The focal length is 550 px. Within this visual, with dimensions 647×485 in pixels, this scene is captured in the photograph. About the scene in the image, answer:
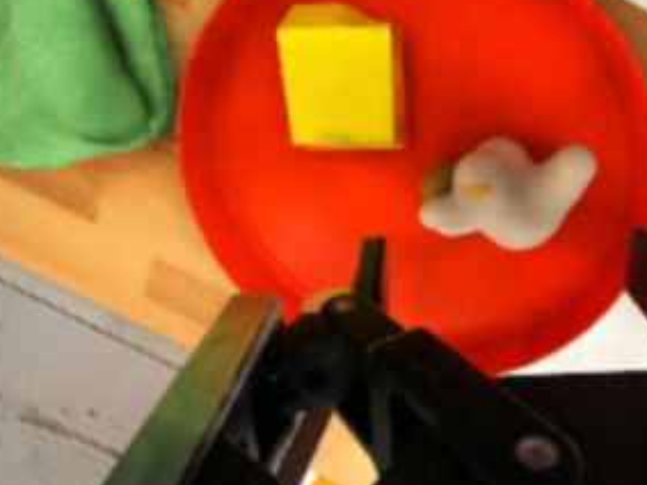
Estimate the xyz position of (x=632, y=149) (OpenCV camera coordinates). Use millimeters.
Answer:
(111, -34, 180)

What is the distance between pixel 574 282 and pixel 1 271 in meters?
0.288

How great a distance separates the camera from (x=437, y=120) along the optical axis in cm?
20.4

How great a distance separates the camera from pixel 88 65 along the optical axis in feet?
0.698

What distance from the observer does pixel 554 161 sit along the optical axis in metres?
0.163

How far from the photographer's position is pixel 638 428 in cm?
7.8

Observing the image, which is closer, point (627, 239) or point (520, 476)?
point (520, 476)

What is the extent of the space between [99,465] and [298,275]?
11.5cm

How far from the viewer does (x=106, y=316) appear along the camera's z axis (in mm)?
316

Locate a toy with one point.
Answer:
(483, 191)

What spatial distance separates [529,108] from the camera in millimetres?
189

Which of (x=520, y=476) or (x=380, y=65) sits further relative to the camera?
(x=380, y=65)

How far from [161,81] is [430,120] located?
10.9 centimetres

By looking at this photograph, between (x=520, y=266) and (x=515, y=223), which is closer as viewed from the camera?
(x=515, y=223)

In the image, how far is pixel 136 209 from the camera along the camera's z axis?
0.280 m

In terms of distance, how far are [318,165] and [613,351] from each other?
0.835m

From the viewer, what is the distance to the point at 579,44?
17.3 centimetres

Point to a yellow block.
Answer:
[328,81]

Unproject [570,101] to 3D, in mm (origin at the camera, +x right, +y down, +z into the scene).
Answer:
(89, -51, 183)
